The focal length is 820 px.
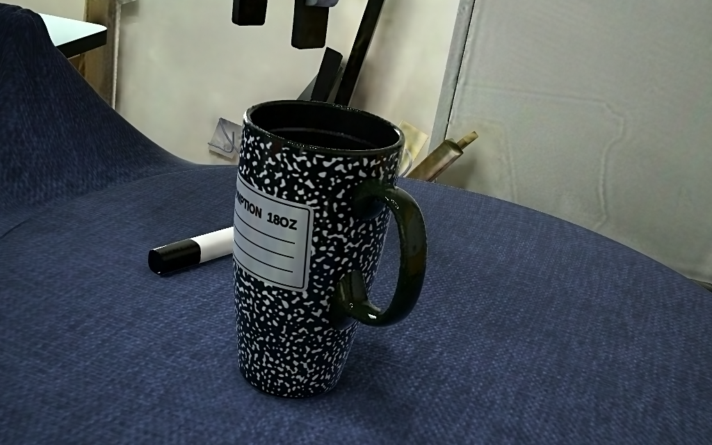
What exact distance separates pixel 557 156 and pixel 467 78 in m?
0.20

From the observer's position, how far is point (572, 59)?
135.0 centimetres

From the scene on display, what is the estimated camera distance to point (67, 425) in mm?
424

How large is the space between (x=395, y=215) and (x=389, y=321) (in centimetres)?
5.5

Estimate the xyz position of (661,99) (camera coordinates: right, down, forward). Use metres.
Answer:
(0.500, -0.202, 1.346)

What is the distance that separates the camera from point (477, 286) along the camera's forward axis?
64.8 cm

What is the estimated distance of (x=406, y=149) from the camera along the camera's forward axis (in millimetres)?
1628

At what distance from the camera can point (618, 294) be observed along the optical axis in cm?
67.5

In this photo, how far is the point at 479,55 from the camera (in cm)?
137.8

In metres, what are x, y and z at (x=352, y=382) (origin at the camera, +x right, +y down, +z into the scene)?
(-0.002, 0.097, 0.500)

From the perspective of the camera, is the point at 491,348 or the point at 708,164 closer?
the point at 491,348

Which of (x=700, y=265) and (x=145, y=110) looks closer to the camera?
(x=700, y=265)

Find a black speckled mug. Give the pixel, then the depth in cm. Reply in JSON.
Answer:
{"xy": [320, 273], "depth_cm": 42.9}

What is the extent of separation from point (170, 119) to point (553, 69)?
2.932 feet

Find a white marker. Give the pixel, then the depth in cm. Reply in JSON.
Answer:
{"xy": [216, 245], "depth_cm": 61.2}

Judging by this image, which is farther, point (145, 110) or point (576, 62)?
point (145, 110)

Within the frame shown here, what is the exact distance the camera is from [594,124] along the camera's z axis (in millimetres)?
1381

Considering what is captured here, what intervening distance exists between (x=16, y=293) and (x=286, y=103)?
222mm

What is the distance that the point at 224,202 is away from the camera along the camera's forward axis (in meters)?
0.72
